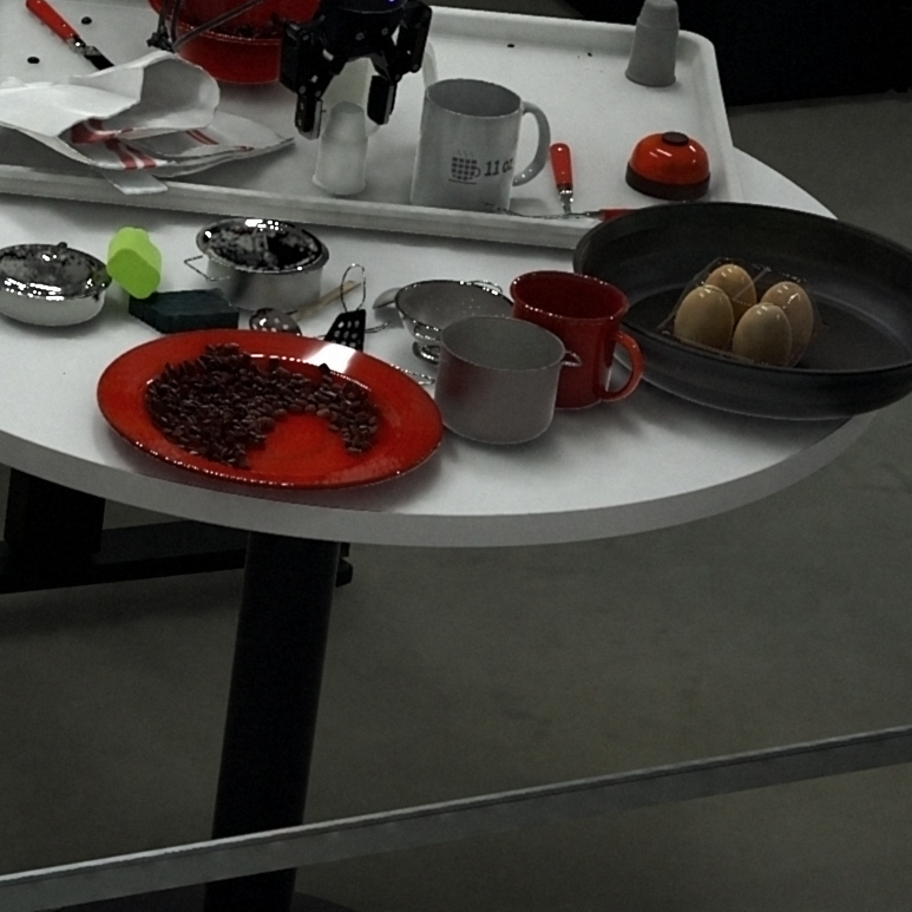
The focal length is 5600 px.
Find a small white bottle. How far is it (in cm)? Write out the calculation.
Pixel: (333, 176)
Edges: (338, 194), (344, 101)
Apparent size = √((344 − 338)² + (194 − 101)²) = 93 px
Physical size ≈ 7.6 cm
Distance from the camera = focal length × physical size / apparent size = 5600 × 7.6 / 93 = 457.6 cm
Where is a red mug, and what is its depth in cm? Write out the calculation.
Pixel: (577, 308)
Edges: (560, 271), (594, 404)
Apparent size = √((594 − 560)² + (404 − 271)²) = 137 px
Physical size ≈ 11.0 cm
Distance from the camera = focal length × physical size / apparent size = 5600 × 11.0 / 137 = 449.6 cm
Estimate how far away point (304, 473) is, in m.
4.125
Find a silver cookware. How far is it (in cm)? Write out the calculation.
Pixel: (274, 254)
Edges: (197, 245), (321, 245)
Apparent size = 321 − 197 = 124 px
Physical size ≈ 10.0 cm
Distance from the camera = focal length × physical size / apparent size = 5600 × 10.0 / 124 = 451.6 cm
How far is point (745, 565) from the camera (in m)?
5.675
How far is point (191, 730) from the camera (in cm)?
524.2
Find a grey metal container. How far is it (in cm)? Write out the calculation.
Pixel: (511, 380)
Edges: (434, 345), (553, 408)
Apparent size = √((553 − 434)² + (408 − 345)²) = 135 px
Physical size ≈ 10.1 cm
Distance from the camera = focal length × physical size / apparent size = 5600 × 10.1 / 135 = 419.0 cm
